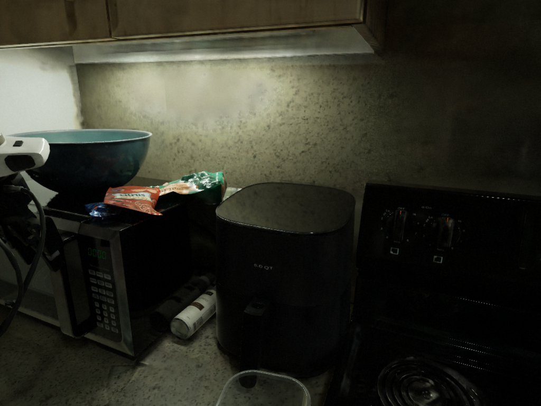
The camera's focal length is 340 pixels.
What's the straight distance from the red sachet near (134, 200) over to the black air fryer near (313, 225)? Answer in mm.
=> 337 millimetres
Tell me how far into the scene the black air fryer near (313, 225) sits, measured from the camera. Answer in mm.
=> 573 millimetres
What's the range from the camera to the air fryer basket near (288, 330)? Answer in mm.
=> 598 millimetres
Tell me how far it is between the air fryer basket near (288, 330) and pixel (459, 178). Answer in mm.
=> 454 millimetres
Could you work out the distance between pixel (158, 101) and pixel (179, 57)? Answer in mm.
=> 132 millimetres
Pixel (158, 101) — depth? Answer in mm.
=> 916 millimetres
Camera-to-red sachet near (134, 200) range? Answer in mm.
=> 641 millimetres
